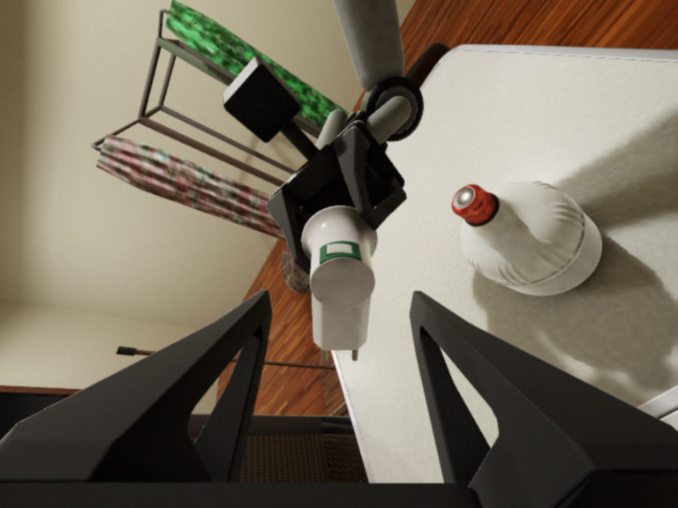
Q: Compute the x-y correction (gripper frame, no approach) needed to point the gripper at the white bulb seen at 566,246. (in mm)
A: 178 mm to the right; 29 mm down
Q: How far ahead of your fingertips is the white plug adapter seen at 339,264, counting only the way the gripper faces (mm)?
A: 17 mm
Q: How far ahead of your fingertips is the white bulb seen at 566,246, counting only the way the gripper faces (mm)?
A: 99 mm
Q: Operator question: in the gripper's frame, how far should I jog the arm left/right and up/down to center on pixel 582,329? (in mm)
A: 230 mm to the right; 119 mm down
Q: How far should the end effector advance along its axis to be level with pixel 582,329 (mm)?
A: 97 mm
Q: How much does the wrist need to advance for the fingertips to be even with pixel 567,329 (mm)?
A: 104 mm
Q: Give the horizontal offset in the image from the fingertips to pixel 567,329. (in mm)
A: 224 mm to the right
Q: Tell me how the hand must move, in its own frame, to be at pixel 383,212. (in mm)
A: 27 mm to the right; 11 mm up; 72 mm forward
